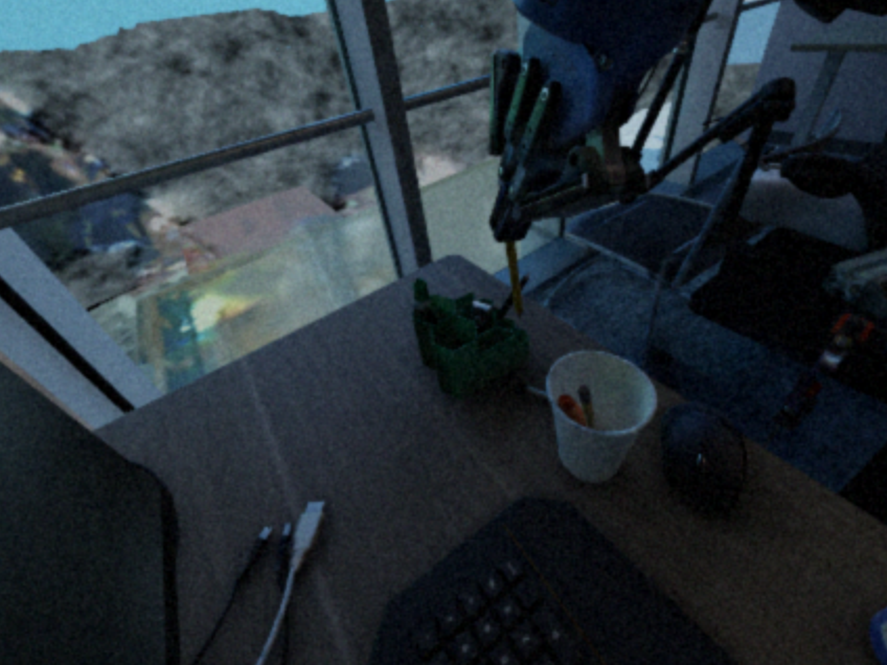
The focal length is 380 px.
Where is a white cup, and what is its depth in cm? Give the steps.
Location: (605, 379)
Opposite edges: (560, 455), (623, 359)
Apparent size = √((623 − 560)² + (455 − 359)²) = 115 px
Physical size ≈ 11.5 cm
Distance from the camera = focal length × physical size / apparent size = 380 × 11.5 / 115 = 38.0 cm
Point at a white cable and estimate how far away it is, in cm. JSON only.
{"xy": [308, 542], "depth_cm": 34.5}
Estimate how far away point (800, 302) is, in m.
0.51
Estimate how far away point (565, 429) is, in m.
0.33
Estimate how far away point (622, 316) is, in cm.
156.3
